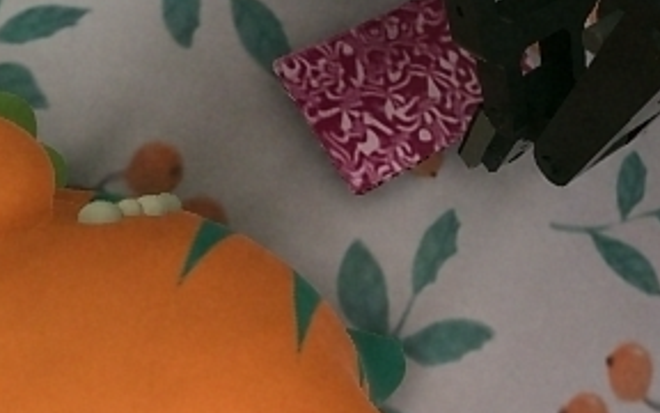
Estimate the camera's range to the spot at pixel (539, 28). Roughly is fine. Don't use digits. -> four inches
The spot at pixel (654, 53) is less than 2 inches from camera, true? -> no
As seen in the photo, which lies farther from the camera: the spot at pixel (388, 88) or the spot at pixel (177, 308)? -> the spot at pixel (388, 88)
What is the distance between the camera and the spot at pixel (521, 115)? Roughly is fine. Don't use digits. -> five inches
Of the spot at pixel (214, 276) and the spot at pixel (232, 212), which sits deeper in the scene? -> the spot at pixel (232, 212)
